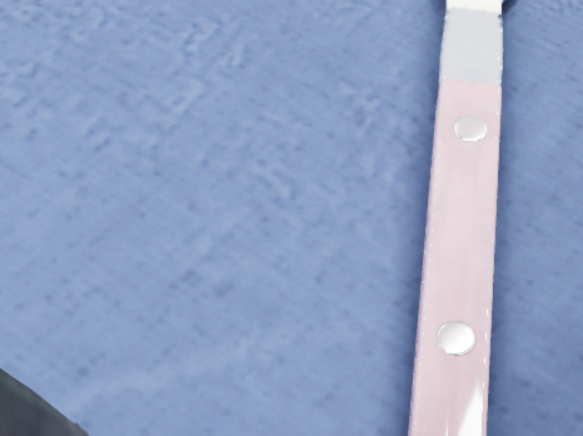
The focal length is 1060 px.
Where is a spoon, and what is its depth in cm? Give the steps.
Location: (466, 236)
Edges: (420, 298), (491, 302)
Size in the image = √((491 - 420)² + (302 - 298)²) = 71 px
Physical size ≈ 1.2 cm
Depth = focal length · physical size / size in the image = 1060 · 1.2 / 71 = 17.9 cm
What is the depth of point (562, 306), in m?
0.186
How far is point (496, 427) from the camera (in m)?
0.171
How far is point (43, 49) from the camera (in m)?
0.218
